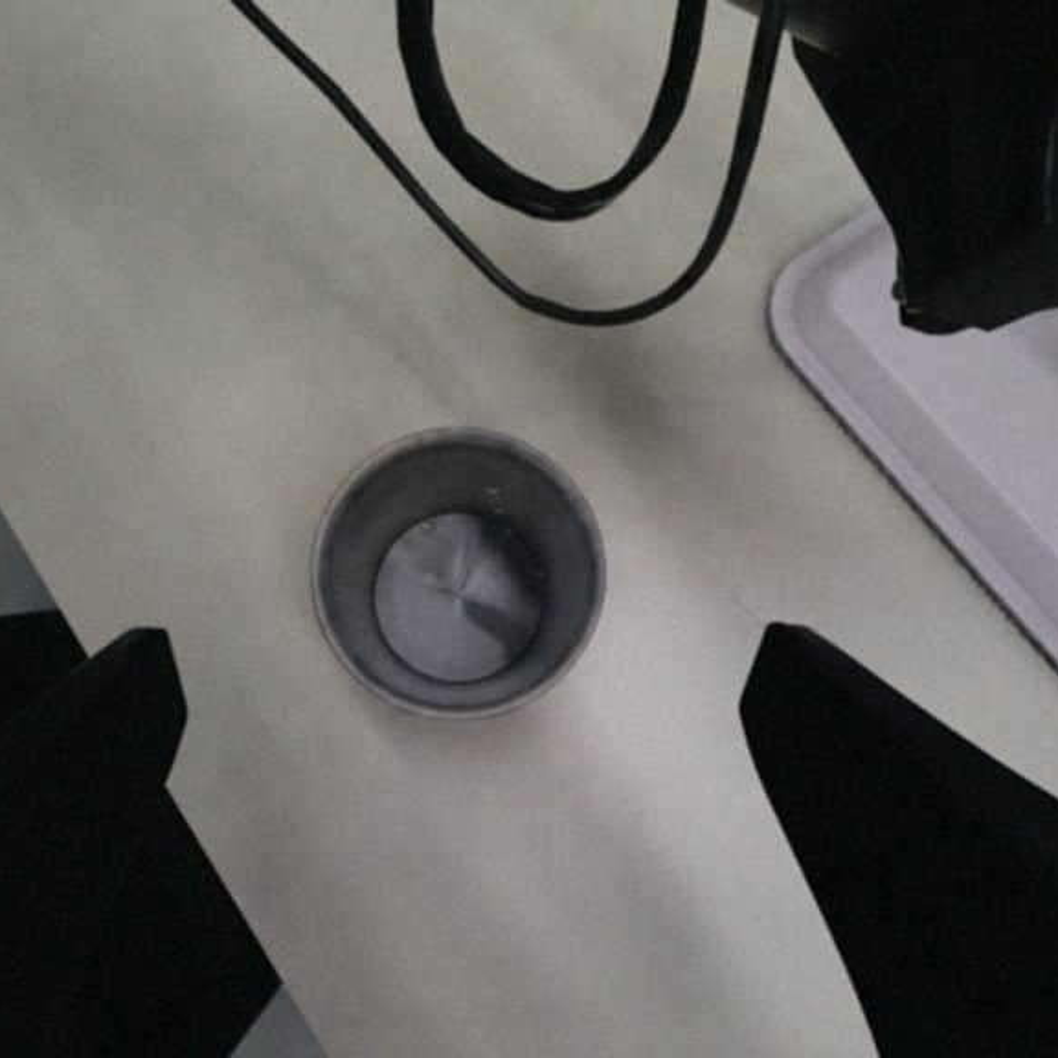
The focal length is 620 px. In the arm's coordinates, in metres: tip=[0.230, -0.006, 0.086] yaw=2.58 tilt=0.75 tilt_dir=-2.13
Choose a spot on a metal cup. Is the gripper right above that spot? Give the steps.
Metal cup: at (423, 597)
Spot straight below the gripper: (461, 662)
Gap right in the image ≈ -0.012 m
Gap up in the image ≈ 0.022 m
Image right, in the arm's axes = (cos(yaw), sin(yaw)) = (cos(2.58), sin(2.58)) = (-0.846, 0.533)
Image up, in the arm's axes = (-sin(yaw), cos(yaw)) = (-0.533, -0.846)
Move = gap right × image right + gap up × image up = -0.012 × (-0.846, 0.533) + 0.022 × (-0.533, -0.846) = (-0.002, -0.025) m
New position = tip + move = (0.230, -0.006) + (-0.002, -0.025) = (0.228, -0.031) m
Distance to move = √((-0.002)² + (-0.025)²) = 0.025 m
Lined up (within 0.02 m)? 0.025 ≥ 0.02, so no
